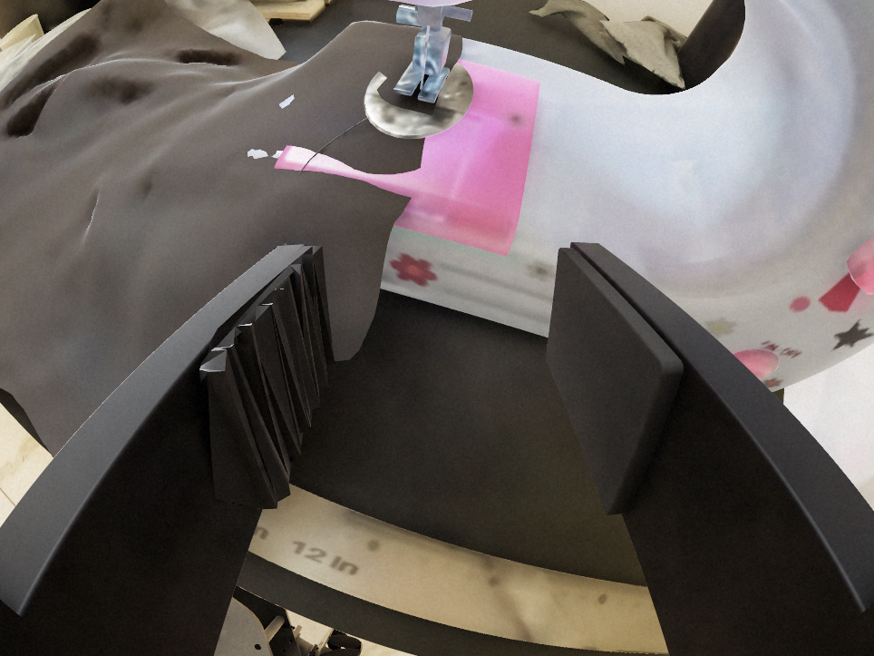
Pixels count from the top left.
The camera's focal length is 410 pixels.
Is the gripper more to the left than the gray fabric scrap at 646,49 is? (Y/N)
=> Y
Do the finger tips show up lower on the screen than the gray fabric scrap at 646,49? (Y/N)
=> Y
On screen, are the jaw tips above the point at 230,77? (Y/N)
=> N
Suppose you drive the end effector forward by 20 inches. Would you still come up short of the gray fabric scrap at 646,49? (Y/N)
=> N
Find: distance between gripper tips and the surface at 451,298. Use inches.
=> 3.5
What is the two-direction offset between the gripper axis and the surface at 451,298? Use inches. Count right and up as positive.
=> [+0.2, -1.3]
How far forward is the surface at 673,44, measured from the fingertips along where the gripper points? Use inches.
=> 11.7
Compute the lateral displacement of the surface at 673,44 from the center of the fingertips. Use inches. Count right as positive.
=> +9.0
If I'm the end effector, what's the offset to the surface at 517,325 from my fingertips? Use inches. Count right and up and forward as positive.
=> [+1.4, -1.9, +3.3]
